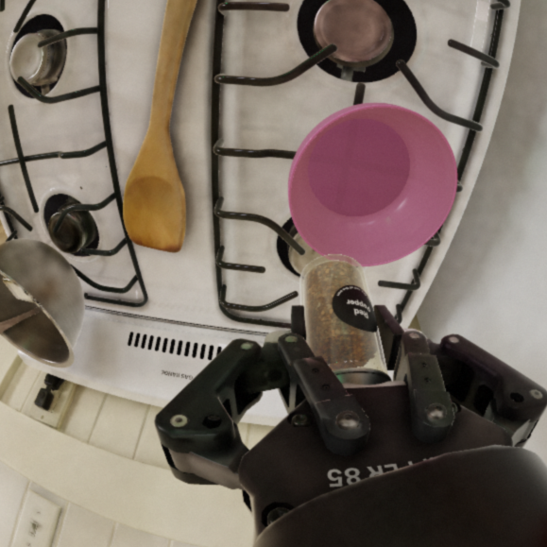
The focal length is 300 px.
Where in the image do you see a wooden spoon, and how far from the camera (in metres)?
[157,223], 0.278 metres

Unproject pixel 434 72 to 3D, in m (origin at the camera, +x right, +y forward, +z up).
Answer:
(0.139, 0.192, 0.178)

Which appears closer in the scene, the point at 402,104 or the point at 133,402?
the point at 402,104

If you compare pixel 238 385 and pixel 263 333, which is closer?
pixel 238 385

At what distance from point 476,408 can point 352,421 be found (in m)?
0.073

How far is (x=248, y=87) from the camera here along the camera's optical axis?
225 mm

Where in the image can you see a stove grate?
(223, 9)

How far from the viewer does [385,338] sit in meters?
0.140

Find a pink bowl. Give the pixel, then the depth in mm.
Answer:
(384, 196), 228 mm

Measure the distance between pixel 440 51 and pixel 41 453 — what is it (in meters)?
0.698

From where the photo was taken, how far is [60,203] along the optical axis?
0.378 m

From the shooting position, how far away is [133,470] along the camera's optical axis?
31.6cm

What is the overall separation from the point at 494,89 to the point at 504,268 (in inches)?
7.91

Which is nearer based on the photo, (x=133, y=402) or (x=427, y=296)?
(x=133, y=402)

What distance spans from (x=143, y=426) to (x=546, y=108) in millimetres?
674

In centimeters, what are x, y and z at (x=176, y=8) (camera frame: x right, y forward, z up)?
(-7.5, 15.1, 19.8)

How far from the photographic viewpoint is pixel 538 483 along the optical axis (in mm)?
25

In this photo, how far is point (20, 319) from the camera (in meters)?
0.287

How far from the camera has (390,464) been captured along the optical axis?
0.199 ft

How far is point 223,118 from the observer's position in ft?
0.763
